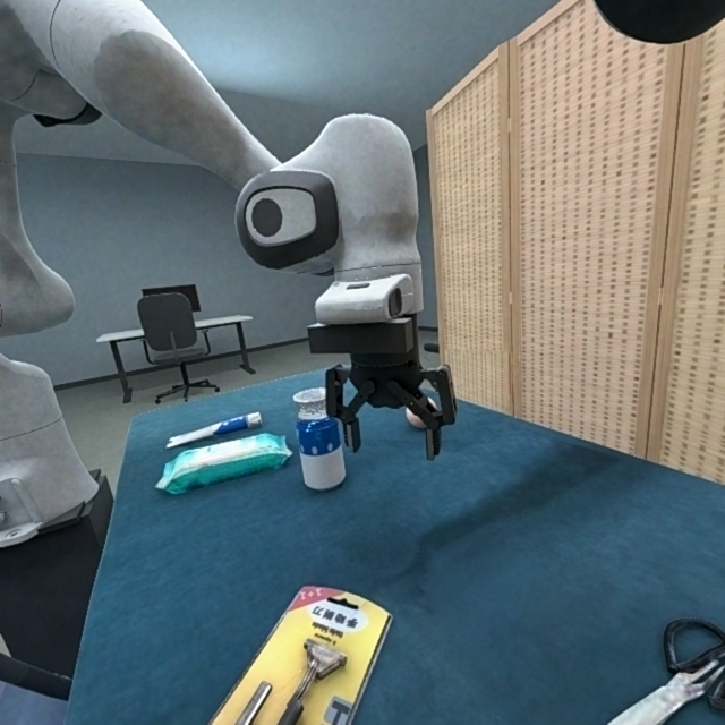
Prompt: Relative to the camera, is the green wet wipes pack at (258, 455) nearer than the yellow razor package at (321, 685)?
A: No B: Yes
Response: A

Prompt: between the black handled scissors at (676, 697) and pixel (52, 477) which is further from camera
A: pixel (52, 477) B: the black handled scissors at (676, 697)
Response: A

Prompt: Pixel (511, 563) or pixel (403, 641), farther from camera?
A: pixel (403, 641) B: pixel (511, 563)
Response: B

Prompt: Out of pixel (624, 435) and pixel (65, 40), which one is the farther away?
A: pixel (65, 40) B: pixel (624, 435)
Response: B

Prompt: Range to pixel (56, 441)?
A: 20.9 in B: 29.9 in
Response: A

